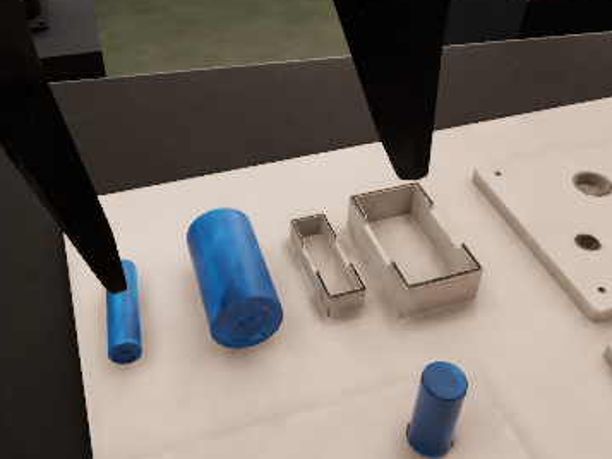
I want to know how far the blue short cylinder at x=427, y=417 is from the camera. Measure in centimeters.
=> About 25.5 cm from the camera.
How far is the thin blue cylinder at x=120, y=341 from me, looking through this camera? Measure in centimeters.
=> That's 29.9 cm.
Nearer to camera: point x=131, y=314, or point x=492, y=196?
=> Point x=131, y=314 is in front.
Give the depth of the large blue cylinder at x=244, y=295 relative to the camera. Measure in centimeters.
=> That's 29.6 cm.
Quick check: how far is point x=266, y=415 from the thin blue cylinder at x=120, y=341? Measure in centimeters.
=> approx 6.8 cm
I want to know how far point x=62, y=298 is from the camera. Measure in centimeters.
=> The depth is 34.2 cm.
